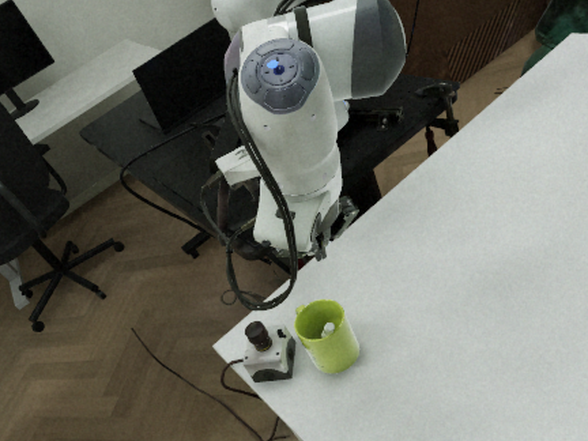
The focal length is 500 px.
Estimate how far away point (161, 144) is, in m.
1.65
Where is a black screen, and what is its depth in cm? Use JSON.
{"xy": [180, 82], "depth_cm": 164.4}
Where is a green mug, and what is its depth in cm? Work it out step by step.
Pixel: (320, 350)
Endpoints: (311, 302), (342, 371)
Size in the image = sqrt((342 - 311)**2 + (371 - 302)**2) = 76 px
Actual size ~ 12.5 cm
Depth = focal length * actual size / size in the image = 500 * 12.5 / 76 = 82.2 cm
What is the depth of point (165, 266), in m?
2.56
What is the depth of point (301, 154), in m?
0.47
